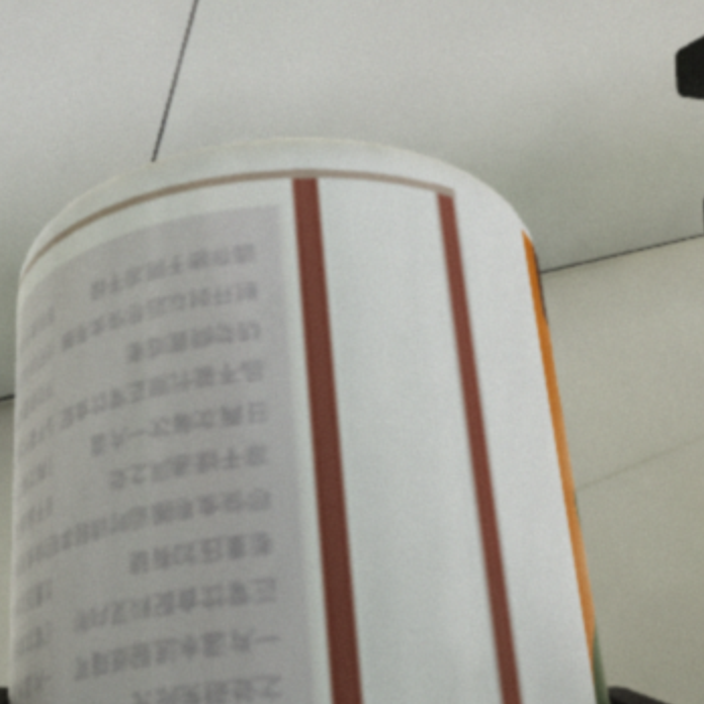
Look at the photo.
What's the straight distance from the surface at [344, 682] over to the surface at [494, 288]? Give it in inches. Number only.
1.4
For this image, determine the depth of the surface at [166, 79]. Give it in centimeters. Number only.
69.4
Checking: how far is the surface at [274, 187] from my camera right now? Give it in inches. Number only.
4.1
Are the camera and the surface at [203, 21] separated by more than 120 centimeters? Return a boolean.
False
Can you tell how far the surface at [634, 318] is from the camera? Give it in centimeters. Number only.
107.0
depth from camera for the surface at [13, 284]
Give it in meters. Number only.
0.706
